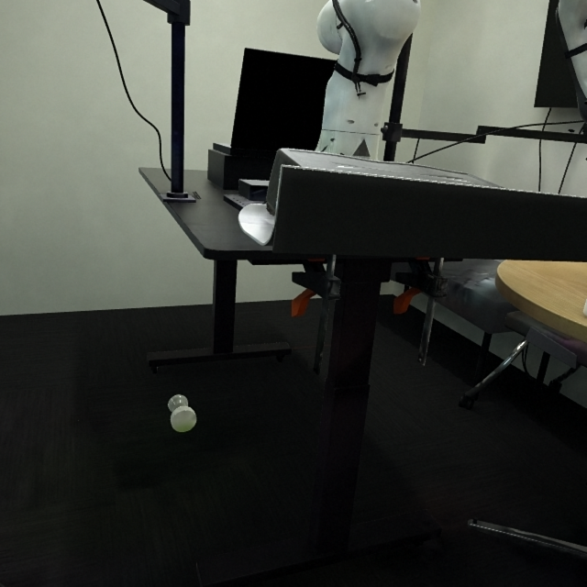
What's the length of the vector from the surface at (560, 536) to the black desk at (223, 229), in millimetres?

about 1197 mm

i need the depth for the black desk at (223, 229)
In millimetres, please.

about 891 mm

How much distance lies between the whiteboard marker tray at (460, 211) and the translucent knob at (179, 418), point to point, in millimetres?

about 162 mm

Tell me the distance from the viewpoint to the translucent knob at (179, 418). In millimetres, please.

about 223 mm

